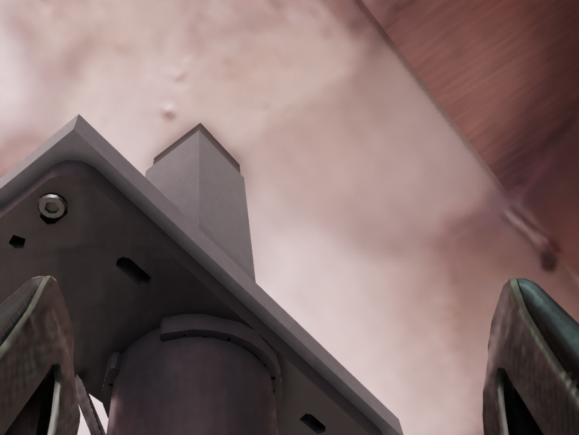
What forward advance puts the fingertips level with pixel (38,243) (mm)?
About 103 mm.
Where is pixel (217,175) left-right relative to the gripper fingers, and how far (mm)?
Something like 38 mm left.
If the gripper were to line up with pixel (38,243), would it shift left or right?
Hmm, left.
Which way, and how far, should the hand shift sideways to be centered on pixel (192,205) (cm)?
4.6 cm left.
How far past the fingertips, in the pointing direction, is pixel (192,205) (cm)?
Around 19.0 cm forward.
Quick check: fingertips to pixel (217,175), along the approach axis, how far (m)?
Around 0.235 m forward.
